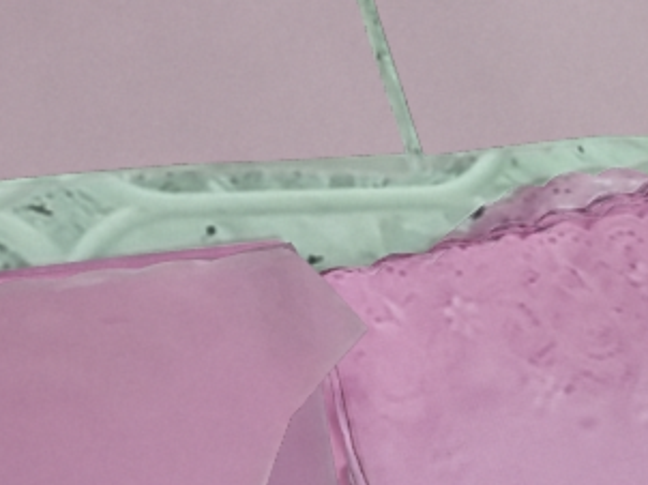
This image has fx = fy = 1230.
depth of the spot at (432,71)
A) 119 mm
B) 429 mm
C) 226 mm
D) 816 mm
B)
farther from camera: the spot at (629,189) or the spot at (470,365)?
A) the spot at (629,189)
B) the spot at (470,365)
A)
Can you measure the spot at (470,365) to the spot at (629,189)?
A) 60 mm
B) 169 mm
C) 101 mm
C)
Check: the spot at (84,101) nearer than 200 mm to camera?
A) No
B) Yes
A)
Where along the depth axis is the spot at (546,320), counting from the camera?
A) 375 mm
B) 248 mm
C) 854 mm
D) 566 mm
A)
